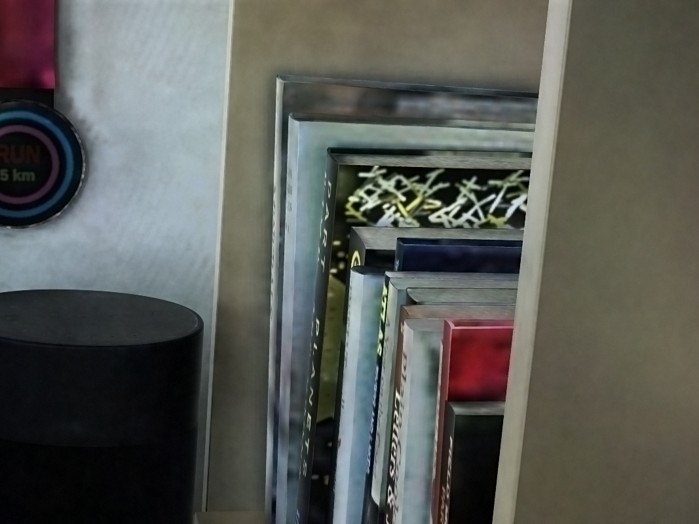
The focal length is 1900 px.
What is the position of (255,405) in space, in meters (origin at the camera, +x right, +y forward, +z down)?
(-0.057, 1.149, 0.087)

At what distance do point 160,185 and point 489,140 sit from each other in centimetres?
24.8

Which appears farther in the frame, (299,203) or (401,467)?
(299,203)

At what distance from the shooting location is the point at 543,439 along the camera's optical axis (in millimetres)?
523

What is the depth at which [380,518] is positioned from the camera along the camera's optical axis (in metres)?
0.966

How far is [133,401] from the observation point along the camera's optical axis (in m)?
1.037

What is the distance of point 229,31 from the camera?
1.085 m

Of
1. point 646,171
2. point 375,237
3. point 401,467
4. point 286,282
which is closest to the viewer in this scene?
point 646,171

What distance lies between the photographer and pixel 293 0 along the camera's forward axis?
1.077 meters

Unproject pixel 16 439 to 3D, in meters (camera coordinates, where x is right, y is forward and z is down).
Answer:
(-0.183, 1.040, 0.098)

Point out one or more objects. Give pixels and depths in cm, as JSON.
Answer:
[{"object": "medal", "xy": [38, 162], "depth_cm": 119.5}]

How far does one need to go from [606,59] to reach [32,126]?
2.442 ft

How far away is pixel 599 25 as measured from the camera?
0.490m

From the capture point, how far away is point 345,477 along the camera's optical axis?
1.012 meters

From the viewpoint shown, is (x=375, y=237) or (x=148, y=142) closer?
(x=375, y=237)

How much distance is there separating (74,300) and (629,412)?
616 millimetres

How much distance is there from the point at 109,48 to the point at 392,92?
8.18 inches

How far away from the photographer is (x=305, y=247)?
1.076 m
